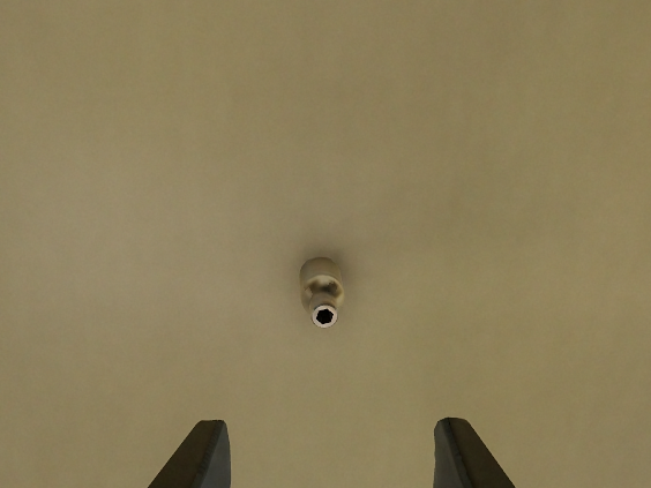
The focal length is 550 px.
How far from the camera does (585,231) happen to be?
158 mm

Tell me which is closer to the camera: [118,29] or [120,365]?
[118,29]

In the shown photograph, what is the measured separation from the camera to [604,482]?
196mm

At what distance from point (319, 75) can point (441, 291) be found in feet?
0.234

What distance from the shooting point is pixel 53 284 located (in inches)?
5.94

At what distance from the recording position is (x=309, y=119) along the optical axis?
140 mm

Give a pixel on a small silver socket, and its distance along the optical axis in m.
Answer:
(328, 286), 0.140 m

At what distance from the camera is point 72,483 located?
0.177 m

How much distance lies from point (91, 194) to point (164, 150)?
0.075 ft

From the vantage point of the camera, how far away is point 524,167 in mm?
149

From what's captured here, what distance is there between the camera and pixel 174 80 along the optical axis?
0.437ft

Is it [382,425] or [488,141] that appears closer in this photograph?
[488,141]

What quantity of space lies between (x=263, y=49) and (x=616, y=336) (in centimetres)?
13.8

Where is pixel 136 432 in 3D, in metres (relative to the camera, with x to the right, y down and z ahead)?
(-0.059, 0.059, 0.172)

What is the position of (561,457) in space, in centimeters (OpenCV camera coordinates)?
(8.1, 7.4, 19.0)

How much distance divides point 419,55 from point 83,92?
0.083 m

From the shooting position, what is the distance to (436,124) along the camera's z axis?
0.469ft
